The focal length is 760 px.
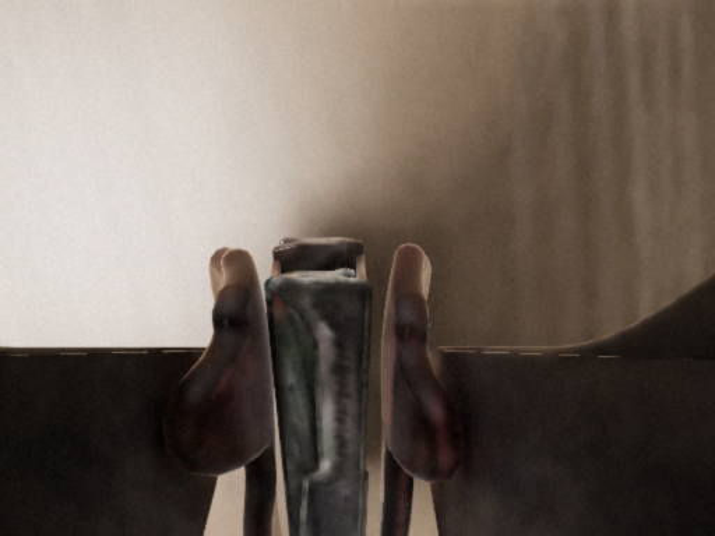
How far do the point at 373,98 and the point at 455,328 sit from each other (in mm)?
41

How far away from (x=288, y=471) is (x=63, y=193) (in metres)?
0.064

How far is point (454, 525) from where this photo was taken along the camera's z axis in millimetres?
82

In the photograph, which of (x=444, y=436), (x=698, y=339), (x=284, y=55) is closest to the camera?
(x=698, y=339)

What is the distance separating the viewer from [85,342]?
132mm

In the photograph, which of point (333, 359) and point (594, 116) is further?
point (594, 116)

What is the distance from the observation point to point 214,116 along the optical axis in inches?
4.83

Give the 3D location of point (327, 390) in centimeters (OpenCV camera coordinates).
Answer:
(-0.3, 1.4, 8.7)

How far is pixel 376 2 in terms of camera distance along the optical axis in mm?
118

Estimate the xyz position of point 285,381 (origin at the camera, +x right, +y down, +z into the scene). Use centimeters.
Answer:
(-0.8, 1.3, 8.8)

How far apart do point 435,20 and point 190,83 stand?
1.57 inches

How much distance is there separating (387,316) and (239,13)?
6.1 centimetres

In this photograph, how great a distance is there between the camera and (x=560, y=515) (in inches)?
1.75

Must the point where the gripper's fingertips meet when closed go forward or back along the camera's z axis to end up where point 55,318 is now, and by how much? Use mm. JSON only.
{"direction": "forward", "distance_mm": 23}

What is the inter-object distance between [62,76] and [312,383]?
0.070 m

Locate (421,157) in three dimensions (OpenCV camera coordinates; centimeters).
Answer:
(1.0, -1.8, 12.4)

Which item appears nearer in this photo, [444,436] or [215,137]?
[444,436]

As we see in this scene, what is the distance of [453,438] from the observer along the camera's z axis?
73 millimetres

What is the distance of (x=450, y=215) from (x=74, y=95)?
6.4 cm

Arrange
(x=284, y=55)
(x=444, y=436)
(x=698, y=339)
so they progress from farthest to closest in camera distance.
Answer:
(x=284, y=55) → (x=444, y=436) → (x=698, y=339)

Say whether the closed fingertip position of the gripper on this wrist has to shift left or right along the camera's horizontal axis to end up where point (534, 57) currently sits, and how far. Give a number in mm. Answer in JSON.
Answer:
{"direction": "right", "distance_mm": 33}

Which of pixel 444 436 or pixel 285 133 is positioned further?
pixel 285 133

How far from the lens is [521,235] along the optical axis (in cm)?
12.6

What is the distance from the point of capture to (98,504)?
2.35 inches

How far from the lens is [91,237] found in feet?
0.419

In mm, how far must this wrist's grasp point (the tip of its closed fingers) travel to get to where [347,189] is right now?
33

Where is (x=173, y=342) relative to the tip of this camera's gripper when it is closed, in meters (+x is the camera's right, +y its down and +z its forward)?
(-0.026, -0.002, 0.023)
